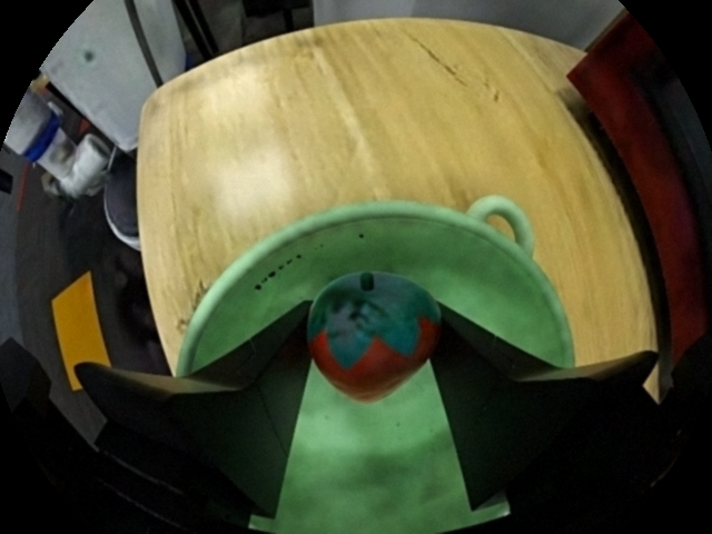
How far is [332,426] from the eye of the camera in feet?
0.380

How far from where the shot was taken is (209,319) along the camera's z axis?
0.230 feet

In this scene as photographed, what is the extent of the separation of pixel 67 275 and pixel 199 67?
180.9 centimetres

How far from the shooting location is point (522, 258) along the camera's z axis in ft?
0.248

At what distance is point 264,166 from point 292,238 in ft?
0.276

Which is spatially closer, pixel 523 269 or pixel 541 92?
pixel 523 269

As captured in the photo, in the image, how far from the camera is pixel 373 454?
0.376 ft

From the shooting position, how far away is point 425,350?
70mm

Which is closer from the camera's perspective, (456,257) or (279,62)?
(456,257)

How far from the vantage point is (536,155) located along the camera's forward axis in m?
0.145

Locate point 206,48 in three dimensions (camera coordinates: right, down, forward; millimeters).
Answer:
(-798, -1166, 853)

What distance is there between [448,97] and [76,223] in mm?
1956

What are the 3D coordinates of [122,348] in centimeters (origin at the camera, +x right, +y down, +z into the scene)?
(-114.6, 40.2, 85.4)

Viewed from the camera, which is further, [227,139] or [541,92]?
[541,92]

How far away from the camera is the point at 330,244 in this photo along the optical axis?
96 millimetres

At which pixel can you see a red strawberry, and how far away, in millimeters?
(379, 353), 64 millimeters

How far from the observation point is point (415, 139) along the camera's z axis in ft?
0.456

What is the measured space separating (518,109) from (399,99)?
0.102m
